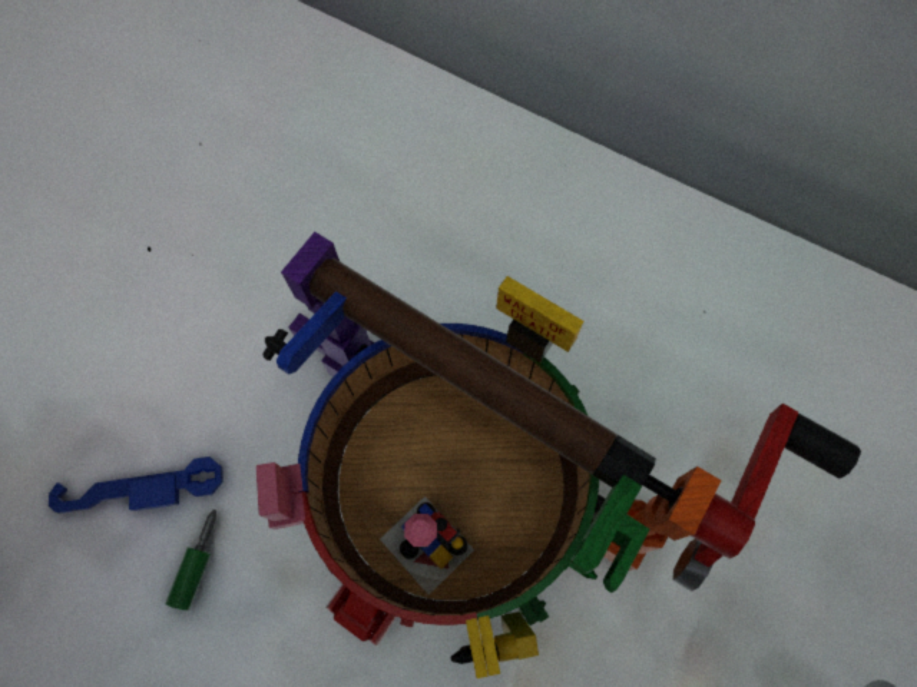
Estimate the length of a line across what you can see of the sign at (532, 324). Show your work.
Physical size: about 5.4 cm
Endpoints: (497, 303), (571, 347)
Size in pixels = sqrt((571 - 497)^2 + (347 - 303)^2) = 86 px
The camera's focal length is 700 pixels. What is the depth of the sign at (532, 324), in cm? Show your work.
Depth = focal length * physical size / size in pixels = 700 * 5.4 / 86 = 44.0 cm
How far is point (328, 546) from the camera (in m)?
0.446
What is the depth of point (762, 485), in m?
0.371
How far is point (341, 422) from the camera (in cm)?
51.4
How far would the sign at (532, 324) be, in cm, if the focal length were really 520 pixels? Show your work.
Depth = focal length * physical size / size in pixels = 520 * 5.4 / 86 = 32.7 cm
